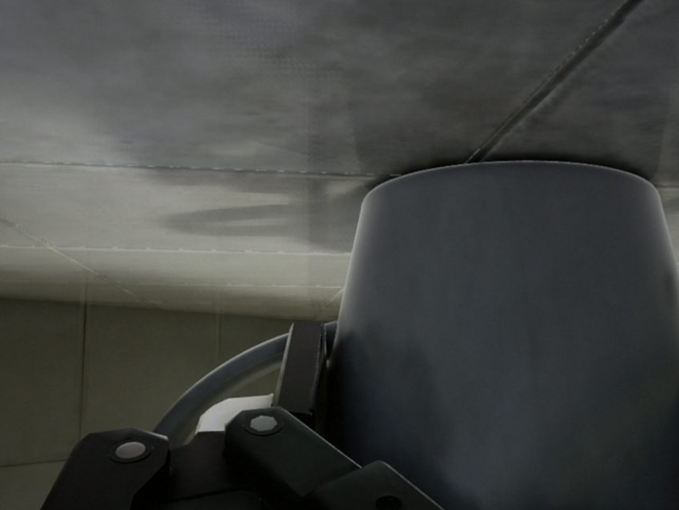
Prompt: Distance to the point at (160, 388) exceeds distance to the point at (648, 415) by how much? [centimeters]
Response: About 40.1 centimeters further away.

Prompt: Does the point at (597, 206) or the point at (541, 83) sit farther from the camera?
Response: The point at (597, 206), I'd say.

Prompt: Work out how far the point at (629, 185) is from the camera's viewpoint. [centimeters]
Response: I'd say 14.4 centimeters.

Prompt: What is the depth value of the point at (570, 156)? [centimeters]
Response: I'd estimate 14.2 centimeters.

Prompt: please estimate depth for the point at (300, 417)
[centimeters]
Response: Looks like 12.3 centimeters.

